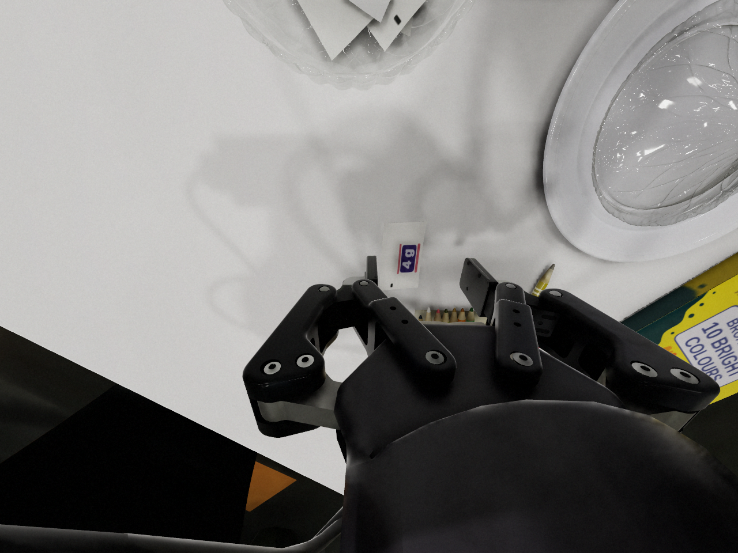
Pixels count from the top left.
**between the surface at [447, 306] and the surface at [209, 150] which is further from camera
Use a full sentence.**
Between the surface at [447, 306] and the surface at [209, 150], the greater distance from the camera belongs to the surface at [447, 306].

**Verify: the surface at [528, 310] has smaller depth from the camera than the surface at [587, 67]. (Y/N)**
Y.

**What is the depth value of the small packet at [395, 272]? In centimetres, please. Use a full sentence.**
The depth of the small packet at [395, 272] is 21.2 cm.

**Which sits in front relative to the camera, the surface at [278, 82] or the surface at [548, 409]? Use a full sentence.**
From the camera's viewpoint, the closer of the surface at [278, 82] and the surface at [548, 409] is the surface at [548, 409].

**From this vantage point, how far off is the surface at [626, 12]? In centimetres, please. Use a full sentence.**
The surface at [626, 12] appears at a camera distance of 13.5 cm.

